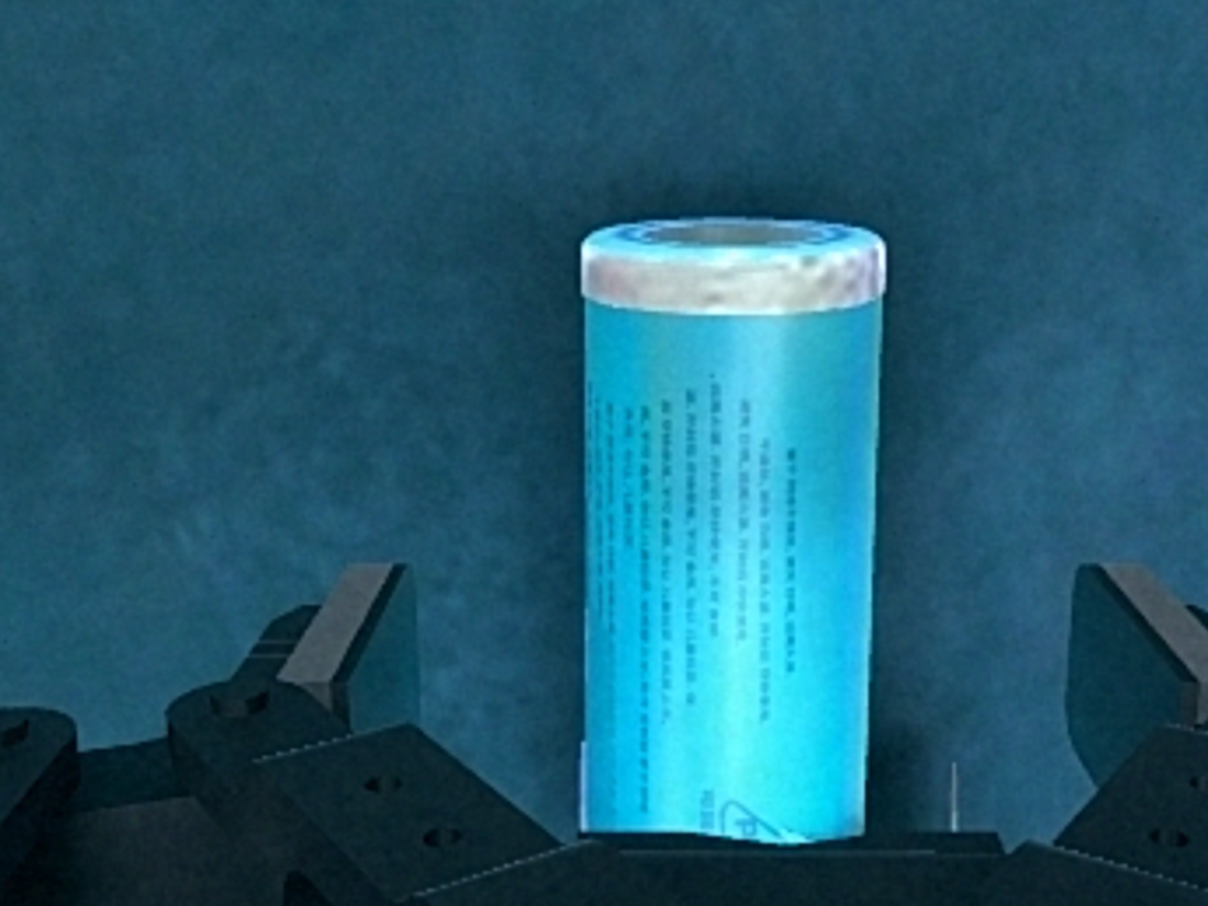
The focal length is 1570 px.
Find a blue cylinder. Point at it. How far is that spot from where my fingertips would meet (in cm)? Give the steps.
Where the fingertips would meet: at (743, 638), depth ≈ 18.2 cm
Blue cylinder: at (709, 323), depth ≈ 21.5 cm
Ahead = object depth − fingertip depth = 21.5 − 18.2 = 3.3 cm
Right of the fingertips ≈ -0.3 cm
Down from the fingertips ≈ -3.9 cm
Distance = √(ahead² + right² + down²) = √(3.3² + (-0.3)² + (-3.9)²) = 5.1 cm
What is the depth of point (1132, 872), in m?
0.092
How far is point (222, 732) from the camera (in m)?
0.128
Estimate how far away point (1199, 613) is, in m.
0.170
